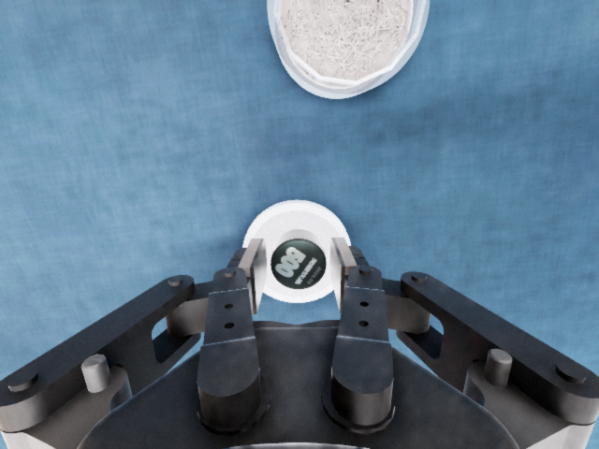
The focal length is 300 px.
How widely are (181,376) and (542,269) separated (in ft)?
0.654

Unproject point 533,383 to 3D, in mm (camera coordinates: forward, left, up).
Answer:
(69, -53, -36)

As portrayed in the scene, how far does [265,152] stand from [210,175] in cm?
3.2

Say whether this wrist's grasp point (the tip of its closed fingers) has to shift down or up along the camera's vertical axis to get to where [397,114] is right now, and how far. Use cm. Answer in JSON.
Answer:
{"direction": "up", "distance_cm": 7.2}

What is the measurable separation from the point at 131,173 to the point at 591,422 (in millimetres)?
189

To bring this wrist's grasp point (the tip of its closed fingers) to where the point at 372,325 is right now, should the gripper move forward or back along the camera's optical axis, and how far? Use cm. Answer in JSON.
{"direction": "back", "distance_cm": 7.9}

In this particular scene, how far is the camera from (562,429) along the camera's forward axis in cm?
6.3

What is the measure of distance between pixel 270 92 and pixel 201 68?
0.034 m

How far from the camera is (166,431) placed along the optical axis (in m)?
0.057

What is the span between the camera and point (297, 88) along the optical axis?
0.146 m

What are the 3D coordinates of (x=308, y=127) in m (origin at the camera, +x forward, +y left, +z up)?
(0.152, -0.004, 0.048)

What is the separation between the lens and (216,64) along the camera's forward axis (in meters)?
0.143

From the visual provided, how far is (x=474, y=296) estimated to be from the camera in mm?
182

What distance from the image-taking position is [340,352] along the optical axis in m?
0.064

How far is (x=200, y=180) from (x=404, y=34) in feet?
0.372

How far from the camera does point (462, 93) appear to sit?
14.7 cm

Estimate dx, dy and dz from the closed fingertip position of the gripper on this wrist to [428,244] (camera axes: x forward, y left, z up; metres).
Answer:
(0.016, -0.073, 0.007)

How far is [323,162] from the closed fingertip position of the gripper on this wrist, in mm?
52

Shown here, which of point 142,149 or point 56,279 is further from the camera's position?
point 56,279

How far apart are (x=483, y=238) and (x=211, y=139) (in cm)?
15.7

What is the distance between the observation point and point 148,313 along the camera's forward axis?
0.092 meters

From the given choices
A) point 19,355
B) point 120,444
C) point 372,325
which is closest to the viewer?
point 120,444

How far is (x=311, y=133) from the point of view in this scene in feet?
0.500

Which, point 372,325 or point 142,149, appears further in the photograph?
point 142,149

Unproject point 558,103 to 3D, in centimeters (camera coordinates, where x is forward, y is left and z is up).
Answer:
(14.8, -12.6, 5.9)

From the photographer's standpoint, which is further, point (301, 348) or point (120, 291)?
point (120, 291)

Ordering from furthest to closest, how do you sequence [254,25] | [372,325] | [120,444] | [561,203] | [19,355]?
[19,355]
[561,203]
[254,25]
[372,325]
[120,444]
